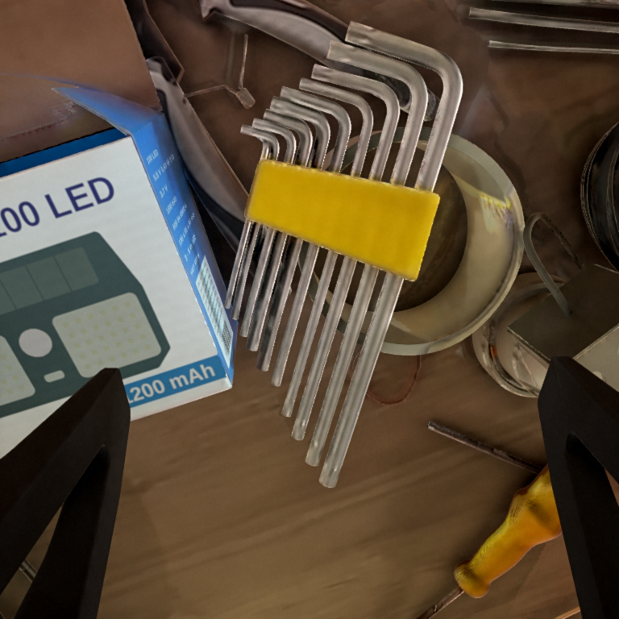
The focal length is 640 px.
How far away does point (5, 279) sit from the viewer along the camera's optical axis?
215 mm

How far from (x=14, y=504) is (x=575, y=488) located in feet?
0.299

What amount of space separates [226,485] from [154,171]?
0.170m

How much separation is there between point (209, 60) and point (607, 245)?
0.187m

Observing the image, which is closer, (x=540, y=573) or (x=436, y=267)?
(x=436, y=267)

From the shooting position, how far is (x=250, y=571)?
1.090ft

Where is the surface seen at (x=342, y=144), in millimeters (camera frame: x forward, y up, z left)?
(228, 59, -12)

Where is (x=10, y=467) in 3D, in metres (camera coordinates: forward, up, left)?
(0.091, -0.022, 0.043)

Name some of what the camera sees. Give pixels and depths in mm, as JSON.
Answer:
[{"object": "thin cord", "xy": [565, 243], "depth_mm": 282}, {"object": "thin metal rod", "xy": [498, 452], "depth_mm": 317}, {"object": "yellow screwdriver", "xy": [534, 500], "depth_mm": 308}]

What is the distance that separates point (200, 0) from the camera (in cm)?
25.0

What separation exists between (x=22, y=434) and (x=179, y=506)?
0.342ft

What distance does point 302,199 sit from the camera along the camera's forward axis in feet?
0.749

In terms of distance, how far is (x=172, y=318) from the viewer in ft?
0.747

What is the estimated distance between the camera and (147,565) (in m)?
0.329

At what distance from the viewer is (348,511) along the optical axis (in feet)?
1.070

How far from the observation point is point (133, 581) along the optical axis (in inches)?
13.01

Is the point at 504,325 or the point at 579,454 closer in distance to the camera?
the point at 579,454
